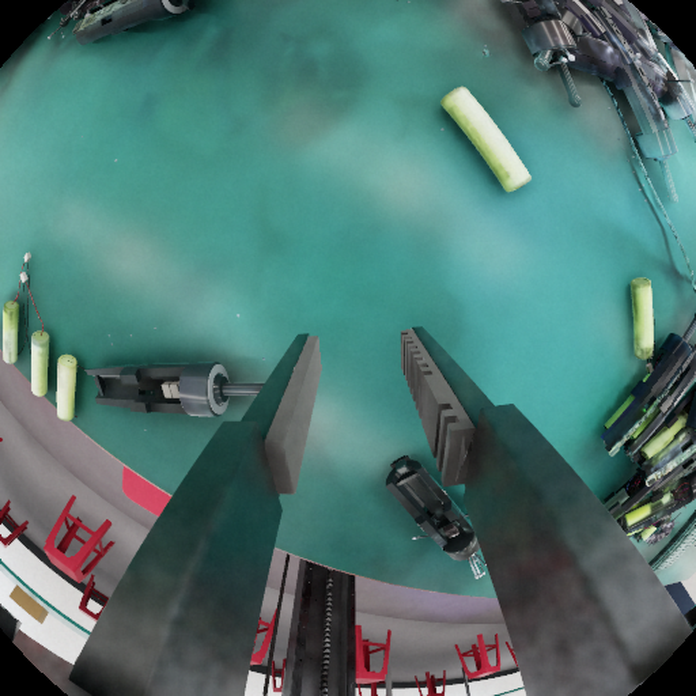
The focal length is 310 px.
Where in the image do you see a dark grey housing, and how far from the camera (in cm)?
(167,379), 13.8 cm

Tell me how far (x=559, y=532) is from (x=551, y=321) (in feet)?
0.500

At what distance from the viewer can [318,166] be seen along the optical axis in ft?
0.386

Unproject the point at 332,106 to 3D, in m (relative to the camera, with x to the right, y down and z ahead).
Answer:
(-0.007, -0.107, 0.108)

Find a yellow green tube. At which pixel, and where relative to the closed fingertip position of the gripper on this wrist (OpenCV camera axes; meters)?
[464,117], offset (0.045, -0.098, 0.002)

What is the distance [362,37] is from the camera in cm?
9.3

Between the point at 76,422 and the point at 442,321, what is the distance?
264 millimetres

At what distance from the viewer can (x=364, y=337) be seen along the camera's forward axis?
0.470 feet

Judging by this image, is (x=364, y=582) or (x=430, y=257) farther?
(x=364, y=582)

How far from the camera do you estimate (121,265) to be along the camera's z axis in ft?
0.429

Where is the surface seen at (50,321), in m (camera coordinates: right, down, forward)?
(-0.204, -0.018, 0.141)

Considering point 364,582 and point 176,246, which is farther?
point 364,582

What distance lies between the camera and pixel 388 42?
0.094 meters

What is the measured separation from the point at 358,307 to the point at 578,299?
0.401 feet

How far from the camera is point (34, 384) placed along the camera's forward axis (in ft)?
0.462

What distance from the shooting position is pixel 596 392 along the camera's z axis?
0.504 feet

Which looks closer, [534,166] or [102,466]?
[534,166]

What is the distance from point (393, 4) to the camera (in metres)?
0.084
